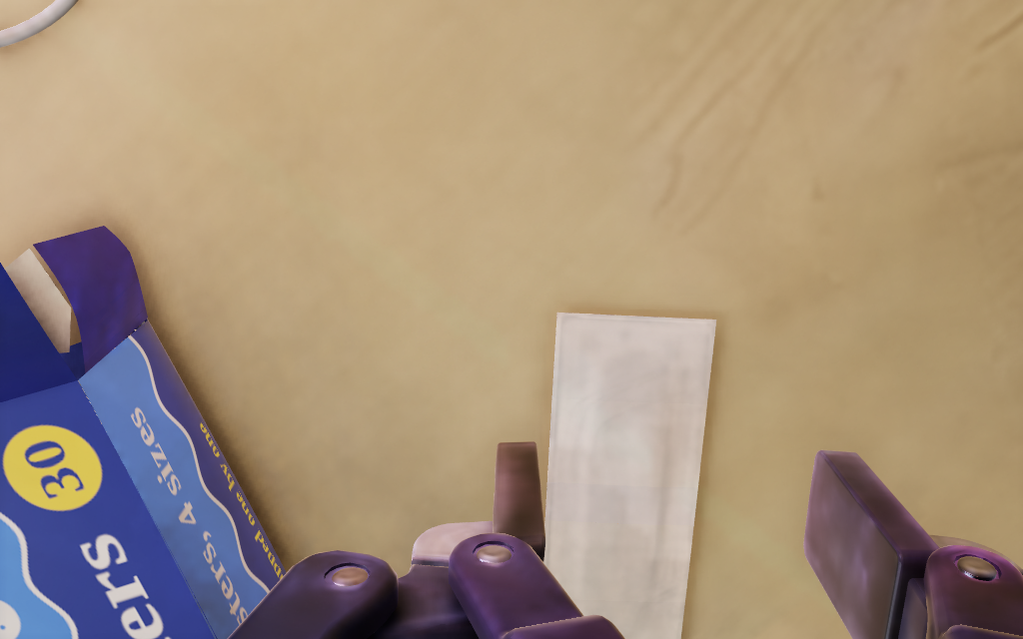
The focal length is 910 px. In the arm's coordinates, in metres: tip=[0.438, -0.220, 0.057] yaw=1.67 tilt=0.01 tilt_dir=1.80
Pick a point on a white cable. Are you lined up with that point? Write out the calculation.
White cable: pixel (7, 34)
Going straight down, the gripper lands at: (638, 406)
Offset right in the picture ≈ -0.133 m
Offset up in the picture ≈ 0.077 m
Picture right, in the arm's axes = (cos(yaw), sin(yaw)) = (cos(1.67), sin(1.67)) = (-0.099, 0.995)
Picture up, in the arm's axes = (-sin(yaw), cos(yaw)) = (-0.995, -0.099)
Move = offset right * picture right + offset up * picture up = -0.133 * (-0.099, 0.995) + 0.077 * (-0.995, -0.099) = (-0.063, -0.140) m
New position = tip + move = (0.438, -0.220) + (-0.063, -0.140) = (0.375, -0.360) m
Distance to move = sqrt((-0.063)^2 + (-0.140)^2) = 0.154 m
Lined up (within 0.02 m)? 0.154 >= 0.02, so no
